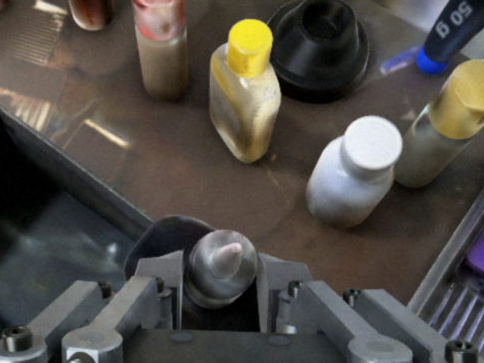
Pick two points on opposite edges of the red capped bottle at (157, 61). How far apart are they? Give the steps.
True size ≈ 3.1 cm
Edges: (141, 64), (187, 58)
Size in the image = √((187 - 141)² + (64 - 58)²) = 46 px
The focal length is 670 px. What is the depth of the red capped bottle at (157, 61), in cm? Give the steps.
Distance = focal length · true size / size in the image = 670 · 3.1 / 46 = 45.2 cm
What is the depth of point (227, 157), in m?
0.46
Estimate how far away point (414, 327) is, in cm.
12.8
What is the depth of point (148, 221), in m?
0.36
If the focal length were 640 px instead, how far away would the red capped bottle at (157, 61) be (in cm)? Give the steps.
Distance = focal length · true size / size in the image = 640 · 3.1 / 46 = 43.1 cm
